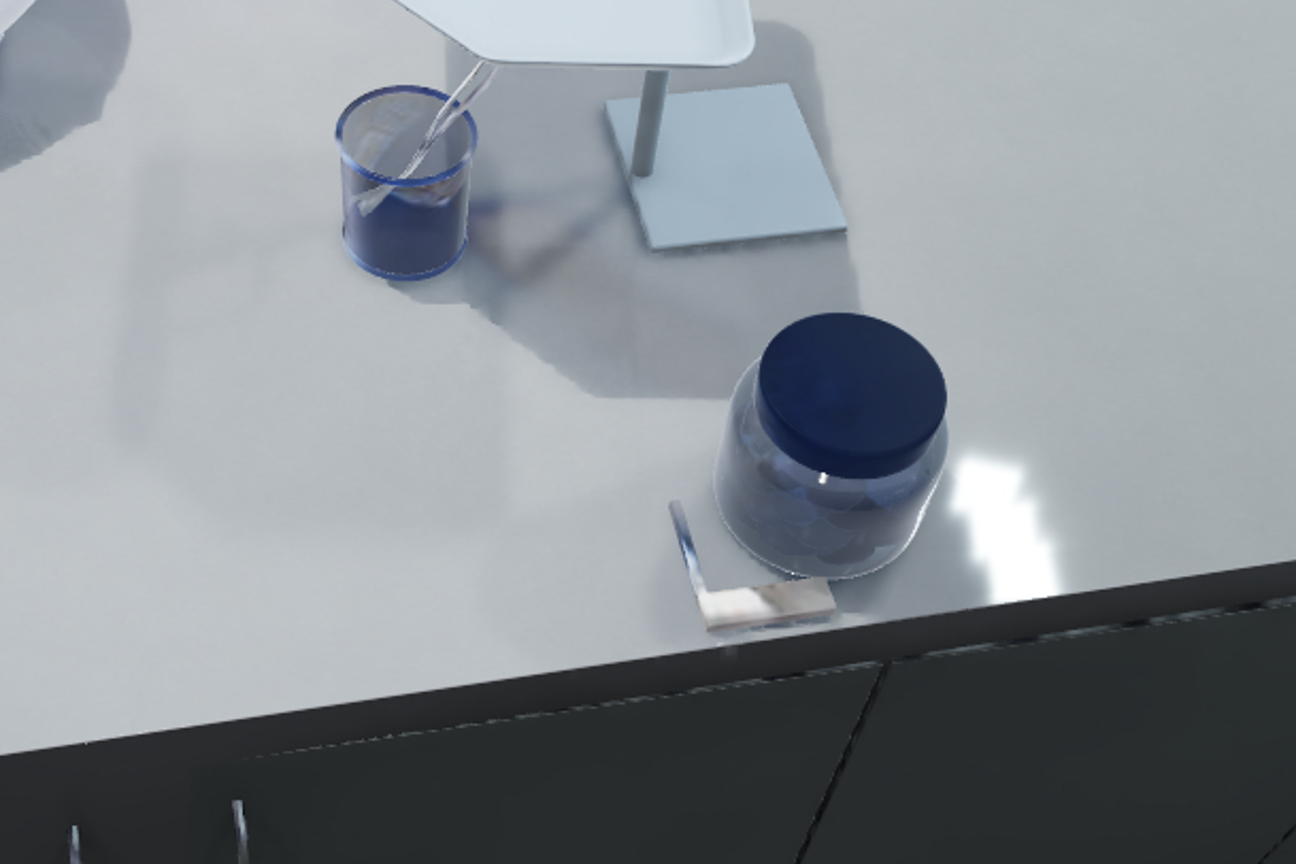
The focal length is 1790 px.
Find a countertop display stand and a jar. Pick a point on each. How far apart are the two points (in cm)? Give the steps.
Countertop display stand: at (743, 164), depth ~ 136.4 cm
Jar: at (824, 450), depth ~ 106.6 cm
Difference across the image ~ 22.7 cm
Depth difference = 136.4 - 106.6 = 29.8 cm
Total distance = sqrt(difference across the image**2 + depth difference**2) = sqrt(22.7**2 + 29.8**2) = 37.5 cm
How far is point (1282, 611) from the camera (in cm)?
123.3
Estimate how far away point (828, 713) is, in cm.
122.7
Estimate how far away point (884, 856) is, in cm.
146.3
